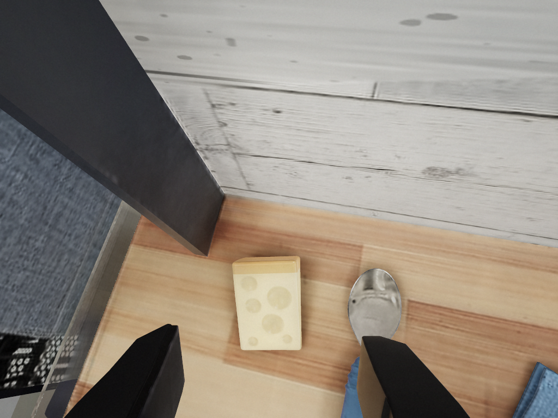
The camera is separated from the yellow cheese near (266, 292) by 8 inches.
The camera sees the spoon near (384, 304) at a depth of 8 inches.
